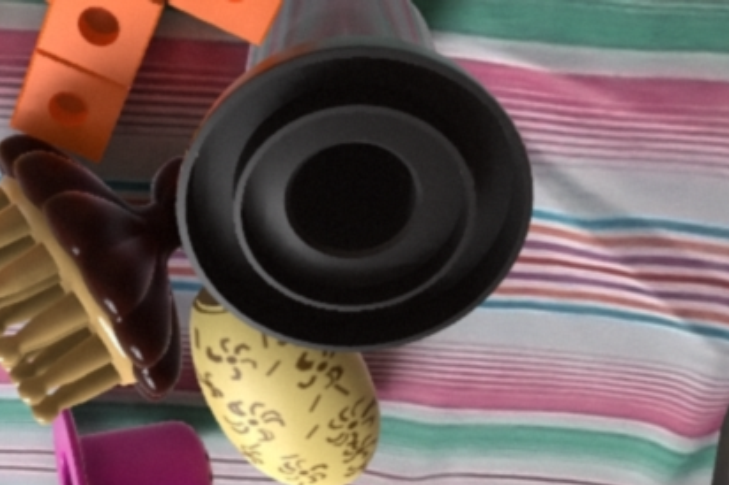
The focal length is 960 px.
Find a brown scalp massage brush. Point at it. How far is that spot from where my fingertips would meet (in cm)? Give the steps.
Where the fingertips would meet: at (323, 482), depth ~ 10.0 cm
Brown scalp massage brush: at (107, 335), depth ~ 19.9 cm
Forward = object depth - fingertip depth = 19.9 - 10.0 = 9.9 cm
Right of the fingertips ~ -4.3 cm
Down from the fingertips ~ -1.4 cm
Straight-line distance = sqrt(forward**2 + right**2 + down**2) = sqrt(9.9**2 + (-4.3)**2 + (-1.4)**2) = 10.9 cm
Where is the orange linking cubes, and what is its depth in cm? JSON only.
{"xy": [87, 110], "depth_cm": 20.8}
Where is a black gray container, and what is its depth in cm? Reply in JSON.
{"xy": [333, 225], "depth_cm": 18.3}
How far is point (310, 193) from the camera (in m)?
0.187
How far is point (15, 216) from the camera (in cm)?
19.7
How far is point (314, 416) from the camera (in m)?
0.252
